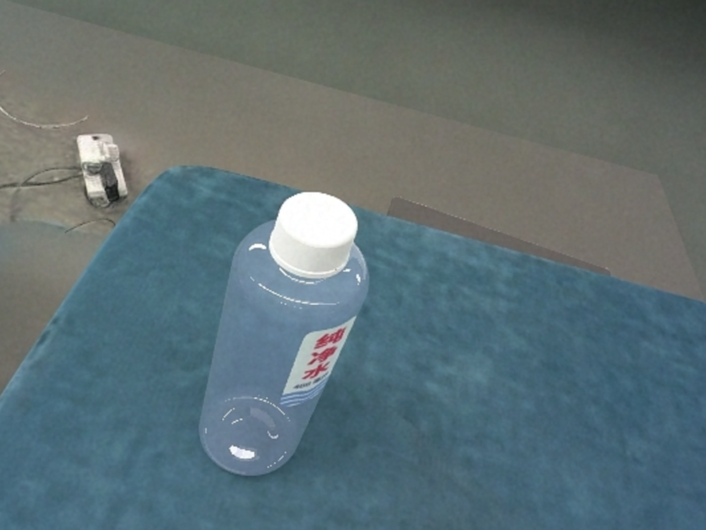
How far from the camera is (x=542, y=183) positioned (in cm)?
209.5

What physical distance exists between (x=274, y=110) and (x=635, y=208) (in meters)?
1.18

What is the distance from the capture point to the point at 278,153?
1.90 metres

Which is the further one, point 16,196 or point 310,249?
point 16,196

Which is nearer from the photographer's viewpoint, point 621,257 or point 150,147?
point 150,147

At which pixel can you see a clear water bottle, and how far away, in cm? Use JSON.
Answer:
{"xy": [284, 372], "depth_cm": 27.9}

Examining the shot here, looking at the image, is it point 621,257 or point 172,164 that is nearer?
point 172,164

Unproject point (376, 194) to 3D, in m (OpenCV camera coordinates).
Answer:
(0.067, -0.199, 1.863)

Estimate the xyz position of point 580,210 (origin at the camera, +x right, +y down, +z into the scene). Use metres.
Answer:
(0.701, -0.169, 2.039)

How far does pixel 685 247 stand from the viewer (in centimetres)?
202.5

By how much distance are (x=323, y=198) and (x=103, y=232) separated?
4.566 ft

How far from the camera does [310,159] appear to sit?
6.258ft

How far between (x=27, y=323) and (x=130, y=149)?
62.1 centimetres

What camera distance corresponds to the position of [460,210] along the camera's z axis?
6.231 ft

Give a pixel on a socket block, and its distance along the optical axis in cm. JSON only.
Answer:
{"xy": [107, 179], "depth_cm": 157.4}

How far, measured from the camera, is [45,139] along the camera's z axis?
5.607ft

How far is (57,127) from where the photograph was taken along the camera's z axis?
1.75 metres

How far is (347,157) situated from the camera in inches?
77.09

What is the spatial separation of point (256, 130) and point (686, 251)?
134.6 centimetres
